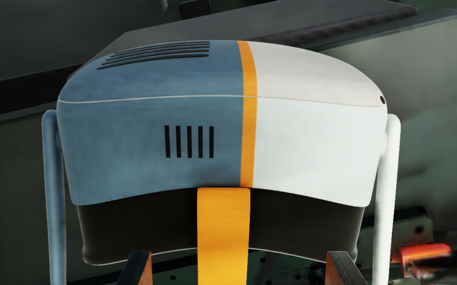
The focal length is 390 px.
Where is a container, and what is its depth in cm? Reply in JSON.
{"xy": [206, 128], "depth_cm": 17.7}
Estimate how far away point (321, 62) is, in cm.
20.7
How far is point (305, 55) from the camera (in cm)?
21.5
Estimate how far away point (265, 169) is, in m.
0.186
